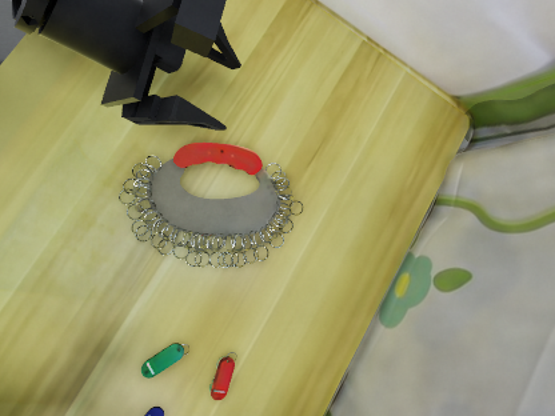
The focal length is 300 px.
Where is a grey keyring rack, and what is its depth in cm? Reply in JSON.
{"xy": [162, 186], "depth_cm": 41.6}
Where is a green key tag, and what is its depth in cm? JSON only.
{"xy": [175, 350], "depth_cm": 40.1}
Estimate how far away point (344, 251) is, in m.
0.45
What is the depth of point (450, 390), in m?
0.28
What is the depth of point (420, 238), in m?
0.47
